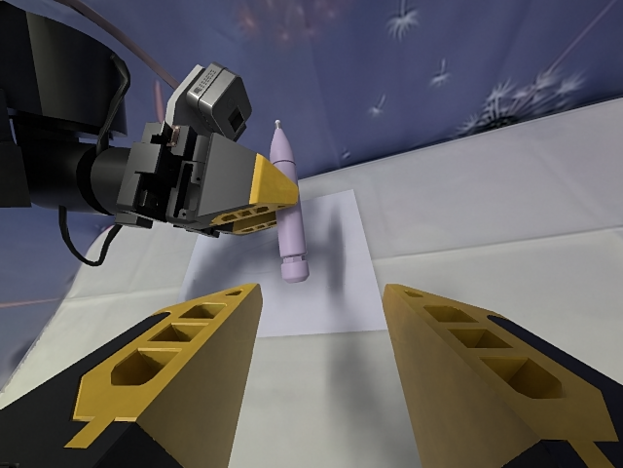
**Question:** Looking at the fingertips, which is closer: point (x=237, y=83) or the light purple tapered cylinder located at (x=290, y=249)?
**Answer:** the light purple tapered cylinder located at (x=290, y=249)

**Question:** What would it take, sideways and vertically, for the arm to point at point (x=612, y=364)? Roughly is fine.
**Answer:** 0.22 meters right; 0.09 meters down

**Question:** How far forward must the end effector still travel before its fingertips come level with point (x=152, y=252)? Roughly is fine.
**Answer:** 0.25 meters

**Question:** How far is it, along the gripper's heading, from the fingertips to point (x=612, y=364)? Roughly is fine.
**Answer:** 0.02 meters

**Question:** In order to align with point (x=152, y=252), should the arm translate left or right?
**Answer:** left

